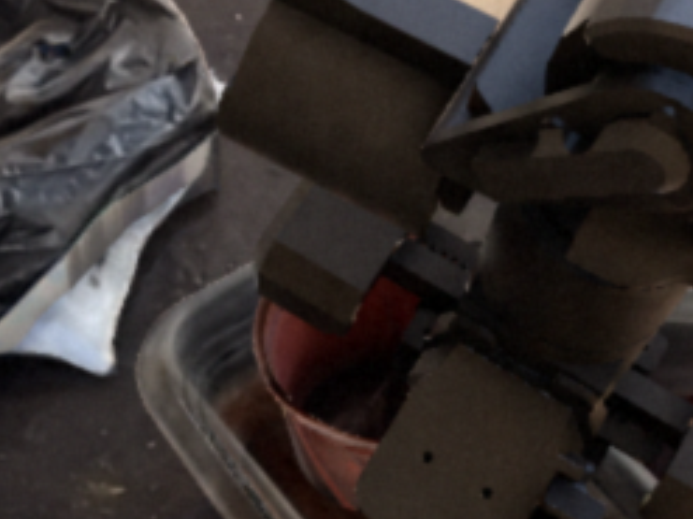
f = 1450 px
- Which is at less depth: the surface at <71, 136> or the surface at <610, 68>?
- The surface at <610, 68>.
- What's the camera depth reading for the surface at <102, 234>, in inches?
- 29.2 in.
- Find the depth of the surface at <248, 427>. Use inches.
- 27.4 in.
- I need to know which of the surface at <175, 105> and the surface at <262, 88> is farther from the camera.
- The surface at <175, 105>.
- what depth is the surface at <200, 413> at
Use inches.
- 25.4 in.
